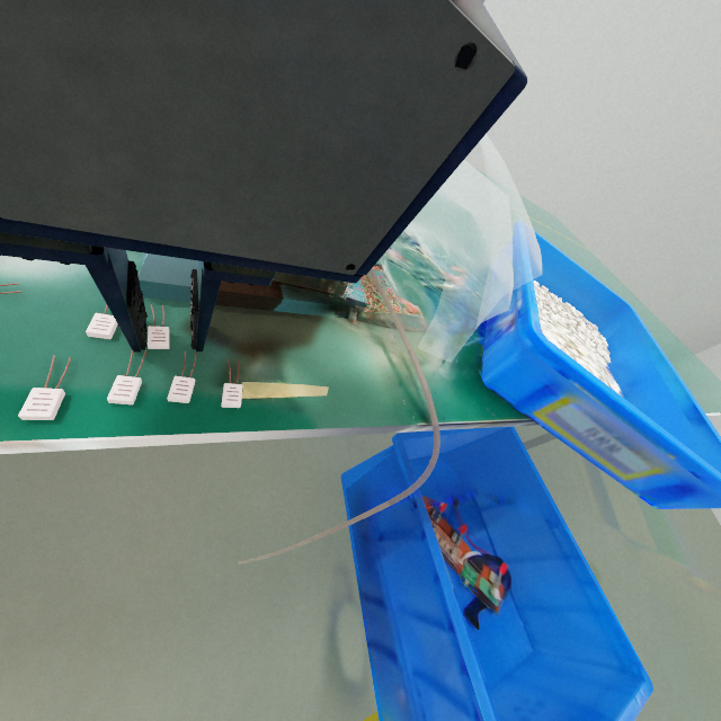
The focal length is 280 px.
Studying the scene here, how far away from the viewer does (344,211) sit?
0.089m

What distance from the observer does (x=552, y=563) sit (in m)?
0.636

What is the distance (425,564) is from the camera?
1.625ft

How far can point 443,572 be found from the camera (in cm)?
46.3

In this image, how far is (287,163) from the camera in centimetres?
7.1

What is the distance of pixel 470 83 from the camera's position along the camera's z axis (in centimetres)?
6.3

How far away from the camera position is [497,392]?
30.1cm

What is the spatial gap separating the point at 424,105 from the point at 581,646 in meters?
0.965

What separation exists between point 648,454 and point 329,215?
1.235 ft

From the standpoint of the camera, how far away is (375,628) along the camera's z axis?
53.9 centimetres

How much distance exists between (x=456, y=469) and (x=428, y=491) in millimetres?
140

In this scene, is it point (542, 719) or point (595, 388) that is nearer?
point (595, 388)

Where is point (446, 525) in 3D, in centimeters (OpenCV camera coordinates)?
(22.2, 42.6, 72.0)

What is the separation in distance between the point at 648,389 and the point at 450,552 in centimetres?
55.3

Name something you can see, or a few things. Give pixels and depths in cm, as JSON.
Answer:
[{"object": "blue bin", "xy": [647, 433], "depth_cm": 24.9}, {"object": "clear plastic bag", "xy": [466, 247], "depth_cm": 31.3}]

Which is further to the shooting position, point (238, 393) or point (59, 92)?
point (238, 393)

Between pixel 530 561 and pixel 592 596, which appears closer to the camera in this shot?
pixel 592 596

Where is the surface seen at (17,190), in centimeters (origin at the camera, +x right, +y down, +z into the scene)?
(-7.8, -3.9, 6.4)
